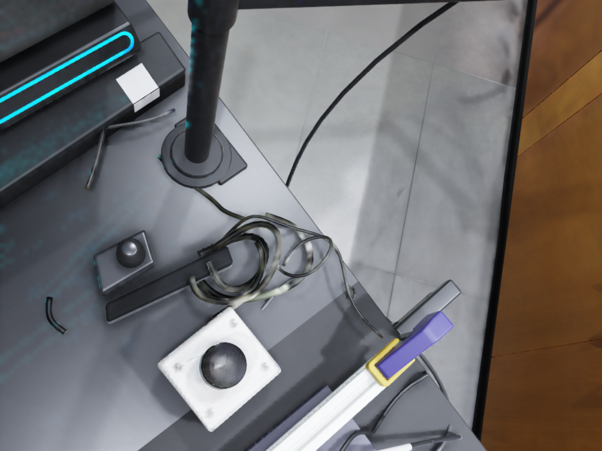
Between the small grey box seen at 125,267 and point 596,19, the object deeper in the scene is point 596,19.
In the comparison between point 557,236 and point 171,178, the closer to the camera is point 171,178.
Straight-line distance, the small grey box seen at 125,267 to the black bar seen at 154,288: 34 mm.
